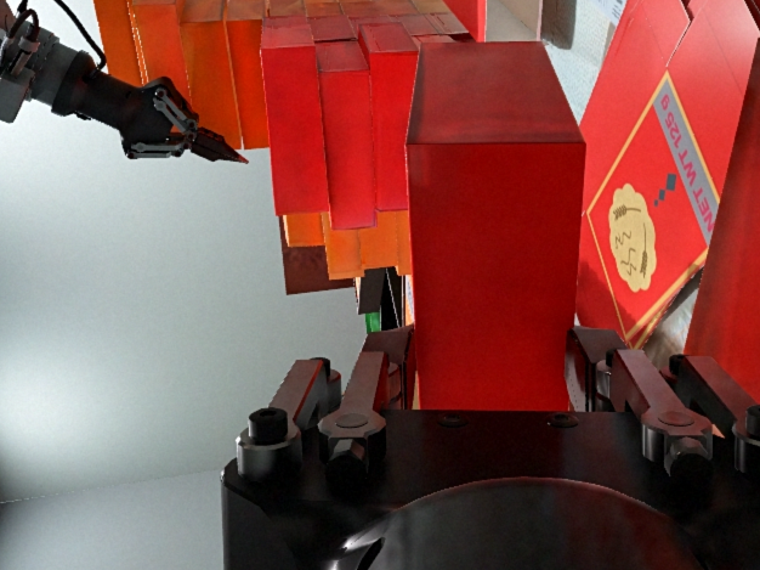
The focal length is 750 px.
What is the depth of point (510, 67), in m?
0.240
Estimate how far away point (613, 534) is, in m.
0.080
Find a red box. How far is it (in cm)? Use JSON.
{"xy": [512, 131], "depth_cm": 18.9}
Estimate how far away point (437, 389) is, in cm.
21.6
